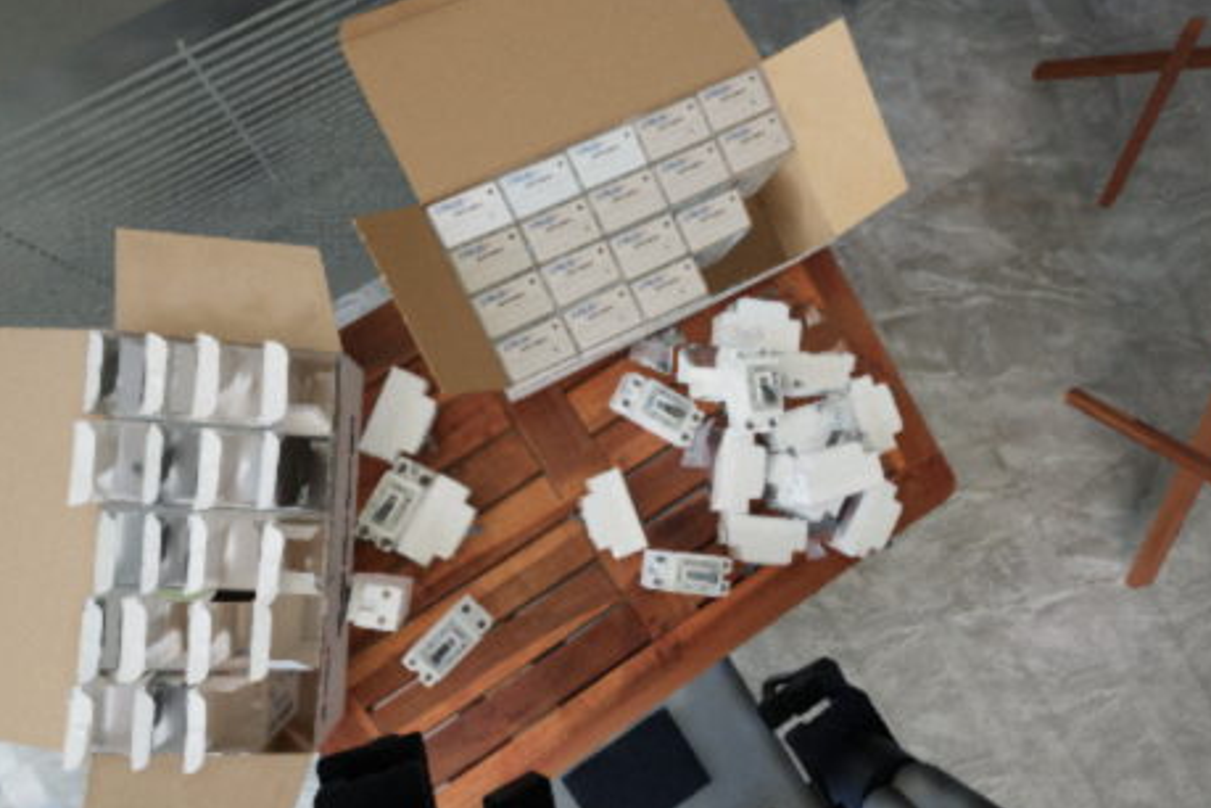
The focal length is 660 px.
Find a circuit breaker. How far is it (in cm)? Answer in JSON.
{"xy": [362, 595], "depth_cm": 54.6}
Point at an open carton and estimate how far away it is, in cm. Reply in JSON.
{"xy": [199, 645], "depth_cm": 48.2}
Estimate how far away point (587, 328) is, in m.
0.558
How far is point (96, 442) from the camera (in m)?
0.486
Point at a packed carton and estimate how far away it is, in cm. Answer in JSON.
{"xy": [518, 357], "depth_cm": 54.9}
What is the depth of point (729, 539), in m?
0.645
